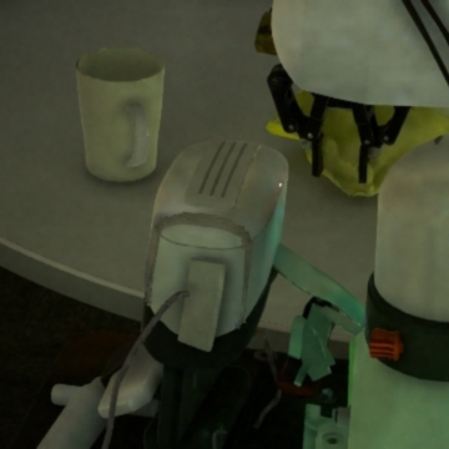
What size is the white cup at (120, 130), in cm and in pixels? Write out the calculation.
Physical size ≈ 12.7 cm
Endpoints: (120, 47), (120, 181)
Size in pixels = 181 - 47 = 134 px
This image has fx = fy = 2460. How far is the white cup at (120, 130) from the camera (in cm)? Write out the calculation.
Distance from the camera = focal length * physical size / size in pixels = 2460 * 12.7 / 134 = 233.1 cm
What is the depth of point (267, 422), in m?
1.86
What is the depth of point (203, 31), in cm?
261.3
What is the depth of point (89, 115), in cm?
225.6
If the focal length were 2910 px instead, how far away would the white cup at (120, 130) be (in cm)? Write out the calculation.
Distance from the camera = focal length * physical size / size in pixels = 2910 * 12.7 / 134 = 275.8 cm
